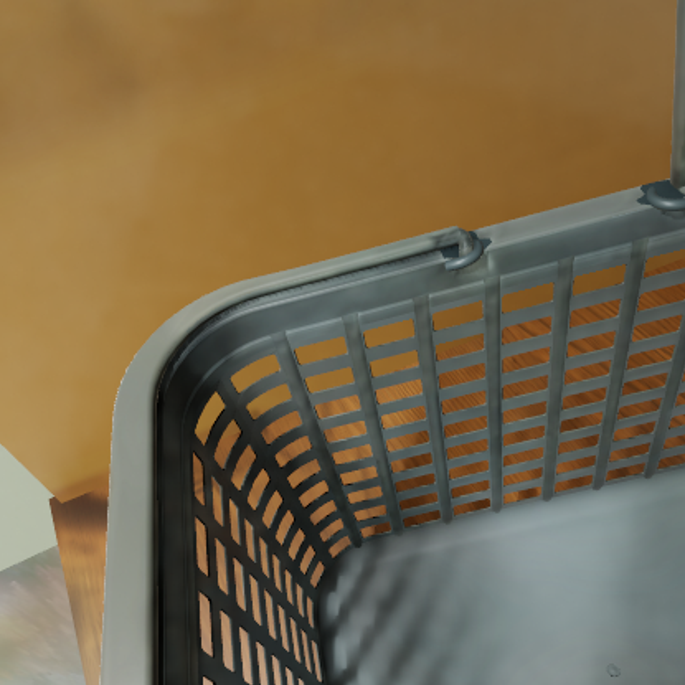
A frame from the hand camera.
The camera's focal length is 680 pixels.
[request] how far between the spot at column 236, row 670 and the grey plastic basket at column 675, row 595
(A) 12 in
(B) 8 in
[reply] A
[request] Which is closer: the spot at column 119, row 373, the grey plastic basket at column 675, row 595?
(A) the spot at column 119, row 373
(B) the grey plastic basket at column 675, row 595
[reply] B
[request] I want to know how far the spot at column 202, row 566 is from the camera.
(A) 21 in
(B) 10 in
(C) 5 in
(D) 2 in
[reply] A
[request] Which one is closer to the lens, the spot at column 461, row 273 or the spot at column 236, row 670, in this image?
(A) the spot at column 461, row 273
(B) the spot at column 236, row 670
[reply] B
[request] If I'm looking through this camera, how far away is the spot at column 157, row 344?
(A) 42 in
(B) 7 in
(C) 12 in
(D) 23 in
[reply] C
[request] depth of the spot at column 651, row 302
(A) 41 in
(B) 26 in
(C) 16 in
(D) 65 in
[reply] B
